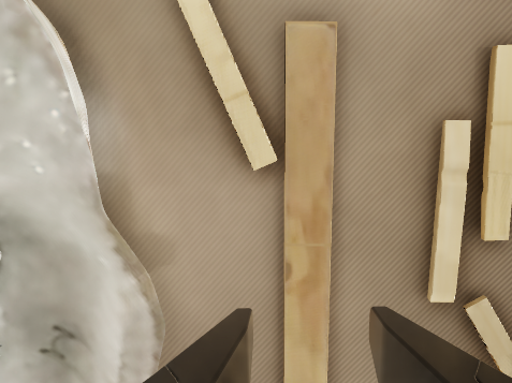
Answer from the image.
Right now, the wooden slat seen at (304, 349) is 0.071 metres from the gripper tips.
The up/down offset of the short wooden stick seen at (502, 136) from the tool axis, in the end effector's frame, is 0.046 metres up.
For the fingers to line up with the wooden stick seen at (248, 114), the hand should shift 0.020 metres left.
